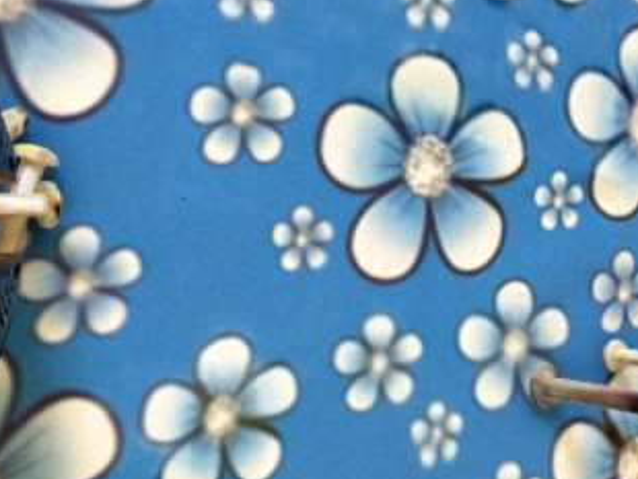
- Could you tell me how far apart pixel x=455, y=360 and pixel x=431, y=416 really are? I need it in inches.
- 0.6in
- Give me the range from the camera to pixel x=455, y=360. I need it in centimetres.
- 27.9cm
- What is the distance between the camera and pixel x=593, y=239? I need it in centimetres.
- 30.4cm
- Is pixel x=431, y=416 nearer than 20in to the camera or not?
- yes
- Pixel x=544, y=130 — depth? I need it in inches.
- 11.6in
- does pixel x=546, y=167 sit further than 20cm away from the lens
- yes
